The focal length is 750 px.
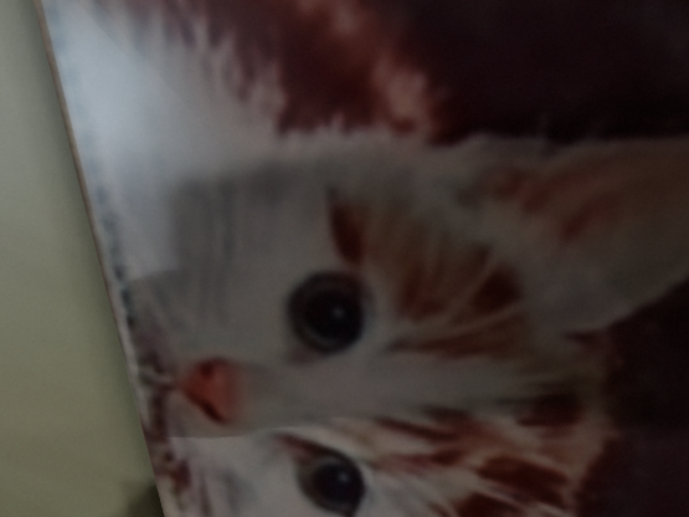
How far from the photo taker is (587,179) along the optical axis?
0.237ft

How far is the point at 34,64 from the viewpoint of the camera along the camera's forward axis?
0.085 meters

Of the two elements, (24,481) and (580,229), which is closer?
(580,229)

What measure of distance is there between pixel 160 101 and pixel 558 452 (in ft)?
0.193

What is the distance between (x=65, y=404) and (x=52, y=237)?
24 mm

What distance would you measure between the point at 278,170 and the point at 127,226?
0.018 meters

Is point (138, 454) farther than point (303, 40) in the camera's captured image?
Yes

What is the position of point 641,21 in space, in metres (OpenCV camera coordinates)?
(0.027, -0.022, 0.066)

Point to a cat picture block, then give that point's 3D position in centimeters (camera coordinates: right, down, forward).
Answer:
(410,300), at (0.7, 0.5, 8.1)

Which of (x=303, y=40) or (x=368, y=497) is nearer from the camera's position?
(x=303, y=40)

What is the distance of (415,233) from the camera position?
0.078 meters

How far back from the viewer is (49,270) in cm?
9.5

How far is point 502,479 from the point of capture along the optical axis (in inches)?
3.52

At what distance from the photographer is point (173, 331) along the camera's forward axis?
0.088 m

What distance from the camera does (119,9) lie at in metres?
0.074

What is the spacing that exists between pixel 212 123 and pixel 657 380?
55 mm

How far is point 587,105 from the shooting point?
69 millimetres

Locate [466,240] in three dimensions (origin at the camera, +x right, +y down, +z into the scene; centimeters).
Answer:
(1.3, -0.2, 7.7)
